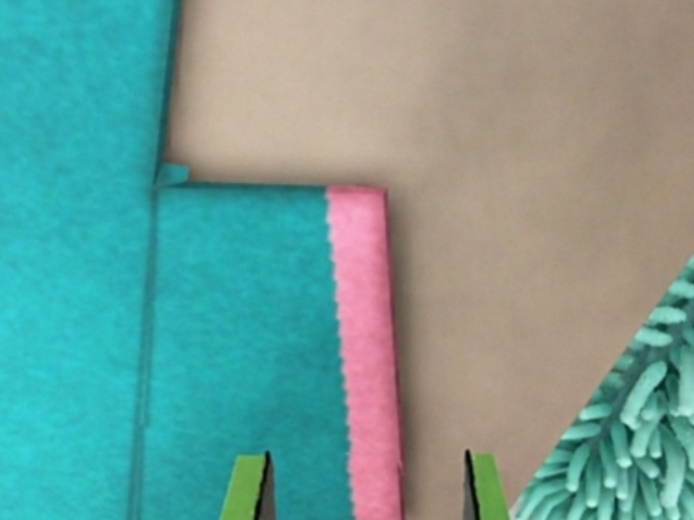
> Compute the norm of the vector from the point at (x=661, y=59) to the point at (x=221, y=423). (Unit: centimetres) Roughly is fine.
approx. 14 cm
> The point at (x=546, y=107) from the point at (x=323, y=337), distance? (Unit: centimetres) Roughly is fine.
approx. 8 cm
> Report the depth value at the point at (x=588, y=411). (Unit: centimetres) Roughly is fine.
approx. 31 cm
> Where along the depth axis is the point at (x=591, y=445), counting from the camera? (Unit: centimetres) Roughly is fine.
approx. 33 cm
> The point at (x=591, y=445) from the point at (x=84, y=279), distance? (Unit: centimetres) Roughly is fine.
approx. 25 cm
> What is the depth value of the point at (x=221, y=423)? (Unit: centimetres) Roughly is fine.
approx. 19 cm
